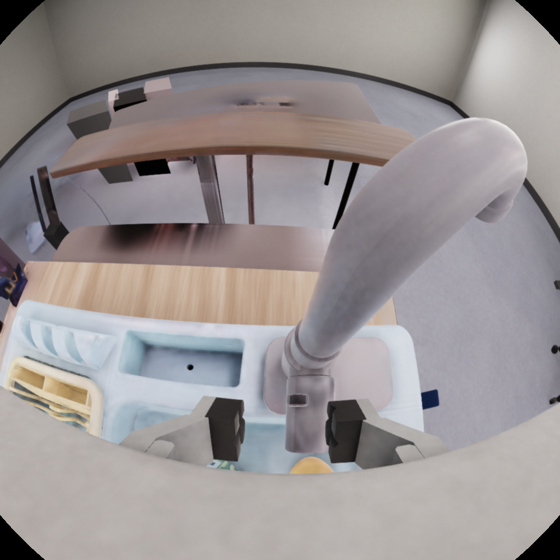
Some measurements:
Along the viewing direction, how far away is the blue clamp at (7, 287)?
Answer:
22.4 cm
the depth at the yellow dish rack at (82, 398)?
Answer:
16.5 cm
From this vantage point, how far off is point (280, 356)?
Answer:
15.6 cm
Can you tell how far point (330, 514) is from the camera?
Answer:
2.4 cm
